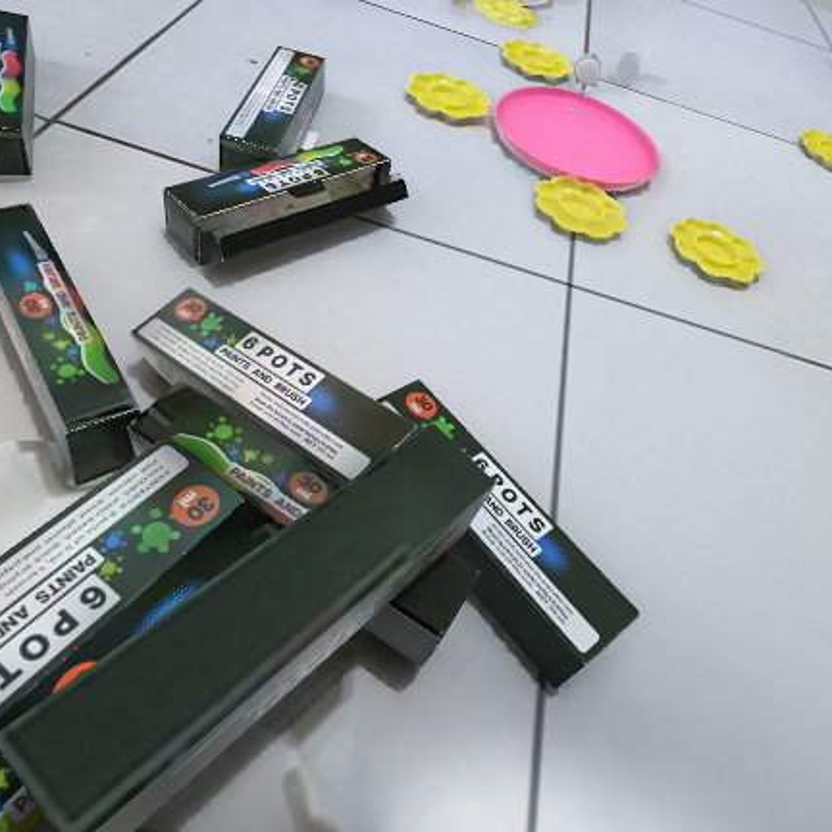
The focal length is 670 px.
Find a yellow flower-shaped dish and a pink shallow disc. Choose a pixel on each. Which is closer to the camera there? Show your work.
Yellow flower-shaped dish: at (609, 214), depth ≈ 57.2 cm
Pink shallow disc: at (530, 124), depth ≈ 65.6 cm
Comparison: 57.2 < 65.6
Closer to the camera: yellow flower-shaped dish
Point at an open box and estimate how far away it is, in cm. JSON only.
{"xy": [224, 201], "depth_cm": 42.0}
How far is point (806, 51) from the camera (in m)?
1.017
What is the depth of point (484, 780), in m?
0.278
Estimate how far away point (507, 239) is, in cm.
52.8
